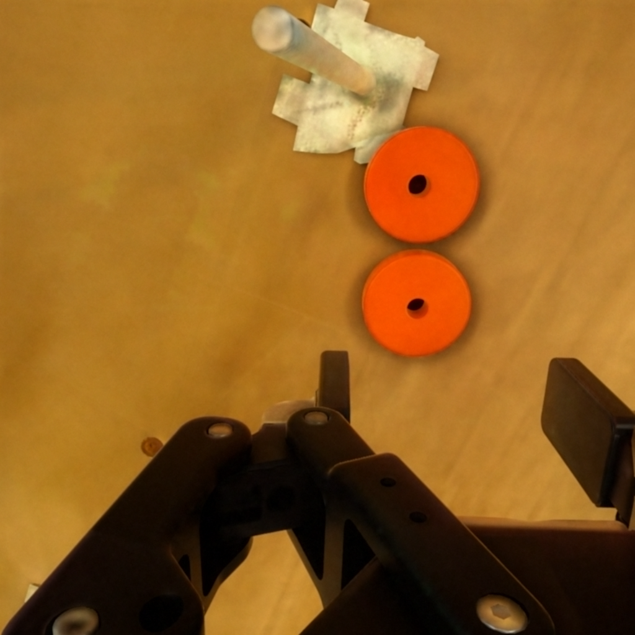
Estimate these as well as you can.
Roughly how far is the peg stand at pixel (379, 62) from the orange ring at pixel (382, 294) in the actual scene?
74 mm
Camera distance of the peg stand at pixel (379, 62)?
192 mm
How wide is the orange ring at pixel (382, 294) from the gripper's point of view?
37 mm
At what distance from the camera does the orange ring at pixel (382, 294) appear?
207 mm
